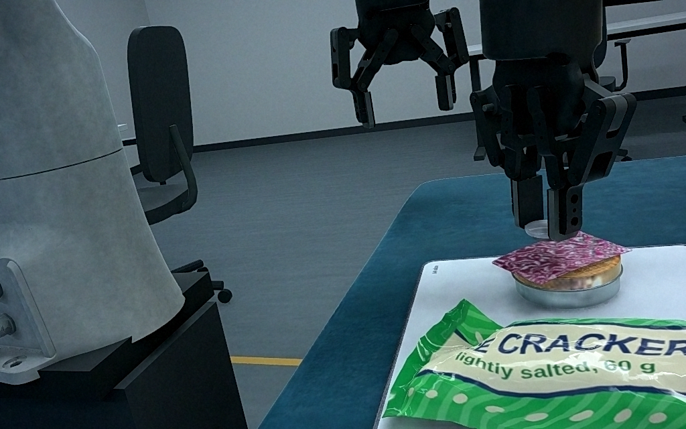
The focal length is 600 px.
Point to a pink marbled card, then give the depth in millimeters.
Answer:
[553, 263], 424 millimeters

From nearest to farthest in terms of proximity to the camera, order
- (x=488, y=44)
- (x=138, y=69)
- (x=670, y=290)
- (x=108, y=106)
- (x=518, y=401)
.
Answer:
1. (x=518, y=401)
2. (x=488, y=44)
3. (x=670, y=290)
4. (x=108, y=106)
5. (x=138, y=69)

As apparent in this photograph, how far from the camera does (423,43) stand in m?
0.611

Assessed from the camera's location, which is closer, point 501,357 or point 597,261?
point 501,357

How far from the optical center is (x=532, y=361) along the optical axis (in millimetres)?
300

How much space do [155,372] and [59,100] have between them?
21.4cm

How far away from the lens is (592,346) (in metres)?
0.296

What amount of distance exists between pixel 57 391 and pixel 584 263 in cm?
38.5

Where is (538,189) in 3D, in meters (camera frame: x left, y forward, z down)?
(-0.144, 0.439, -0.019)

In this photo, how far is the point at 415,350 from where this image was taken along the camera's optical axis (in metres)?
0.361

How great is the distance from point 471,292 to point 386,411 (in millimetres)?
168

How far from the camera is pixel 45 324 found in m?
0.429

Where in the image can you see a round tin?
(569, 299)

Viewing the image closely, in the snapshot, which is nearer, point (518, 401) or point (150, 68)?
point (518, 401)

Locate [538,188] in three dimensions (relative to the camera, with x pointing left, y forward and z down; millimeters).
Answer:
(-144, 438, -19)

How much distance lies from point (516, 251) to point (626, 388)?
0.620ft

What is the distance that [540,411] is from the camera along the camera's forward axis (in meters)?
0.294

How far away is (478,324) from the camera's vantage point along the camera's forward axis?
365 mm

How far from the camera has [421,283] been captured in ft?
1.632
